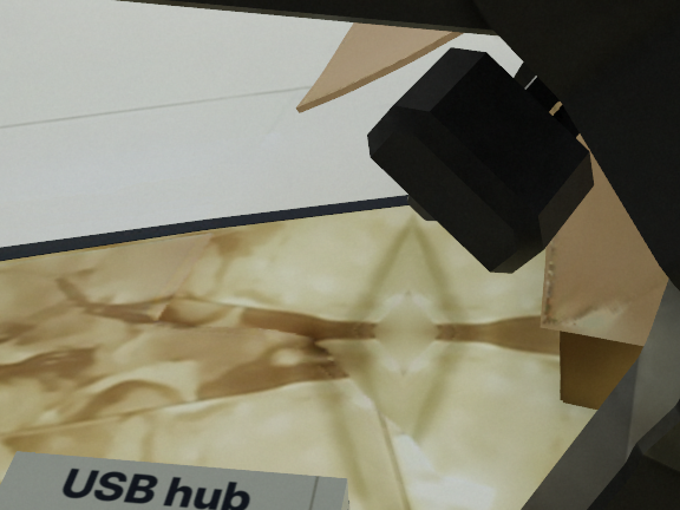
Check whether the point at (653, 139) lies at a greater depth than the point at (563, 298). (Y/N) N.
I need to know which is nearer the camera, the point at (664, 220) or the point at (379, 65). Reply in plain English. In the comparison between the point at (664, 220) and the point at (379, 65), the closer to the camera is the point at (664, 220).
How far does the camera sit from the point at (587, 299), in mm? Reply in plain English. The point at (587, 299) is at a depth of 595 mm.
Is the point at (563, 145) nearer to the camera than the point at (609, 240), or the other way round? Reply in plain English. Of the point at (609, 240) and the point at (563, 145), the shallower in depth is the point at (563, 145).
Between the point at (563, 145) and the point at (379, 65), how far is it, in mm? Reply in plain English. Between the point at (379, 65) and the point at (563, 145), the distance is 266 mm.
